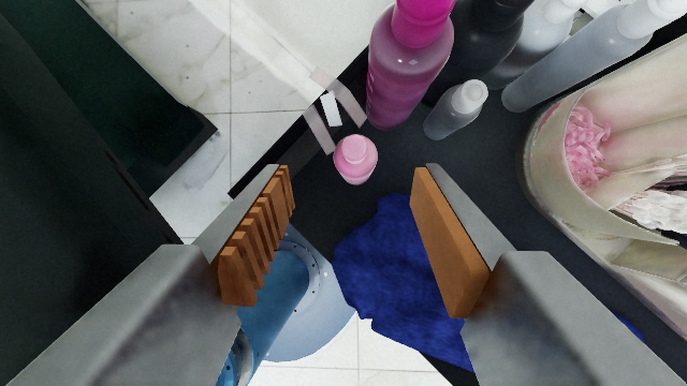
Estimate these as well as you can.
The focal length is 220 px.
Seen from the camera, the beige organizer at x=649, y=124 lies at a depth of 17.0 centimetres.
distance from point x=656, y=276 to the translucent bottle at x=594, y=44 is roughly 20.3 centimetres
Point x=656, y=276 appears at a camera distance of 18.6 centimetres.
